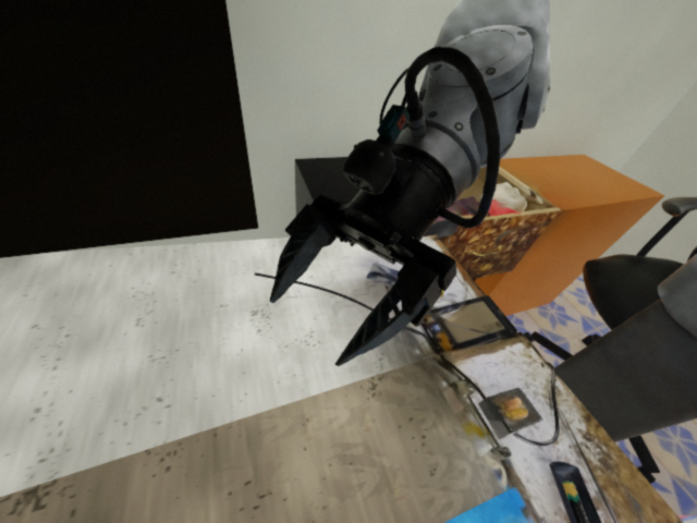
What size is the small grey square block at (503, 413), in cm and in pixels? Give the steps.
Real span: about 5.8 cm
Endpoints: (489, 421), (530, 401)
Span in the image = sqrt((530 - 489)^2 + (421 - 401)^2) = 46 px
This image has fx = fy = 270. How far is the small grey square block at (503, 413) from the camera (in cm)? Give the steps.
Distance from the camera = focal length * real span / span in the image = 270 * 5.8 / 46 = 34.0 cm
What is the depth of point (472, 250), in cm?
82.3
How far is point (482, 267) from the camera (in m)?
0.93
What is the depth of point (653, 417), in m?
0.36
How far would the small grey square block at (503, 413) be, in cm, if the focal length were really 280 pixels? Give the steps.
Distance from the camera = focal length * real span / span in the image = 280 * 5.8 / 46 = 35.3 cm
